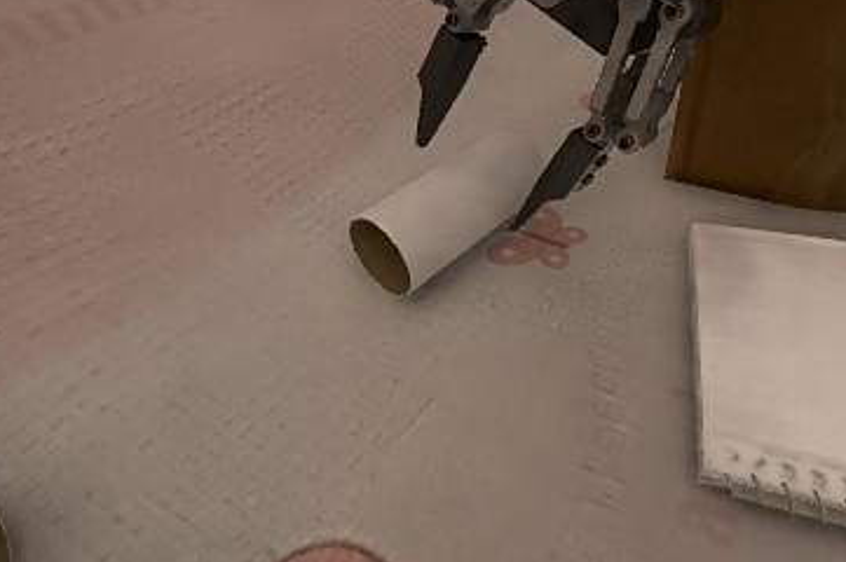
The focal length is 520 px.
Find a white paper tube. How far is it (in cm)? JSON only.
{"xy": [394, 232], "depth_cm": 22.4}
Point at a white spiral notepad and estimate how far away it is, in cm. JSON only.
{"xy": [819, 439], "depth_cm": 17.1}
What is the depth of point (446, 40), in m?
0.22
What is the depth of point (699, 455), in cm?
17.6
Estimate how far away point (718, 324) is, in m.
0.21
